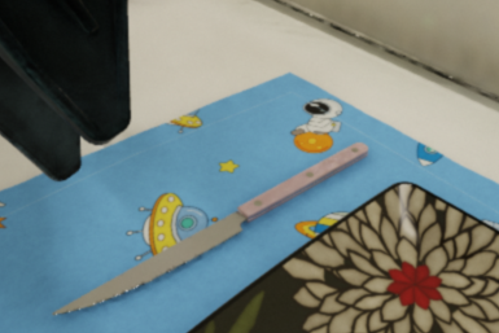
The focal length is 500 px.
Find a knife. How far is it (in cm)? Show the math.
Pixel: (298, 187)
Edge pixels: (82, 309), (368, 146)
Size in the image = √((368 - 82)² + (309 - 146)²) = 329 px
Physical size ≈ 21.8 cm
Depth = focal length · physical size / size in the image = 500 · 21.8 / 329 = 33.1 cm
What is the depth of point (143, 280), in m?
0.280
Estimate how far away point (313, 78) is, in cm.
48.5
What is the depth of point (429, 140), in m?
0.408
